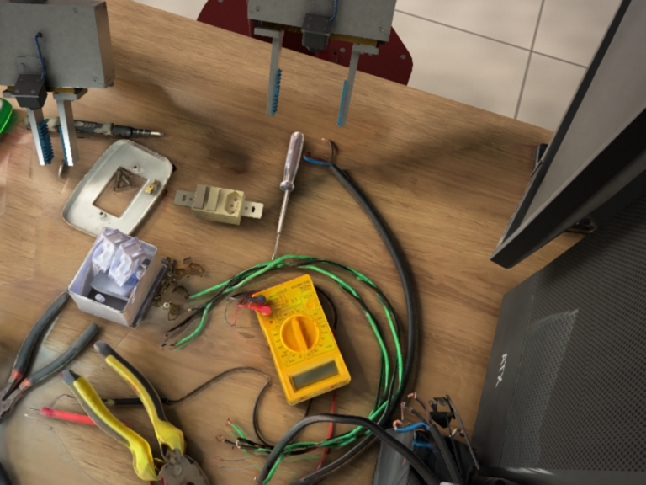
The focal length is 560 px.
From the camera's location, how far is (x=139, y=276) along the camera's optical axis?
590 mm

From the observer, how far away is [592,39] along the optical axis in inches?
70.07

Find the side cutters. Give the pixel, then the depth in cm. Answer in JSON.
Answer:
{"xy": [39, 324], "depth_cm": 61.9}

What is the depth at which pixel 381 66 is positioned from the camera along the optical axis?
1.299 m

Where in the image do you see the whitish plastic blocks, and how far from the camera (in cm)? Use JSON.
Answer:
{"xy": [109, 247], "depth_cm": 59.8}

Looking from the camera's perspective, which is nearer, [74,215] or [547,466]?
[547,466]

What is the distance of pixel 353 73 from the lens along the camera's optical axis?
59.0cm

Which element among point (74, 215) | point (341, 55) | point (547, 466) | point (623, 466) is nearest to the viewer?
point (623, 466)

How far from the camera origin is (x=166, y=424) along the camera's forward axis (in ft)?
1.886

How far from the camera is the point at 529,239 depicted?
0.448m

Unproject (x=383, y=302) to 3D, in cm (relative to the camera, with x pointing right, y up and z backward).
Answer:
(7.1, -7.0, -65.7)

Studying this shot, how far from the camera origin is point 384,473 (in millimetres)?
558

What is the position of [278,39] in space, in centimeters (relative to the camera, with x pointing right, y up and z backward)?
(-4.5, 20.8, -58.1)

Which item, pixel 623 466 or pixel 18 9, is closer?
pixel 623 466

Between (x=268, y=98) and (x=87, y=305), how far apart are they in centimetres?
29.6

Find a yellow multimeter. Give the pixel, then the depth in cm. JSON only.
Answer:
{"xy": [307, 329], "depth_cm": 62.2}

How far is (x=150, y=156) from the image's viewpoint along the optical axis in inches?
27.95

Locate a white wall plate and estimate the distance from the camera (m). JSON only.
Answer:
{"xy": [124, 155], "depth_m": 0.708}

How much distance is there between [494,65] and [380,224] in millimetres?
1243

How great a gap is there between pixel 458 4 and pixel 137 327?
5.189 feet

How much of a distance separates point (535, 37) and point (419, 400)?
1.589 meters
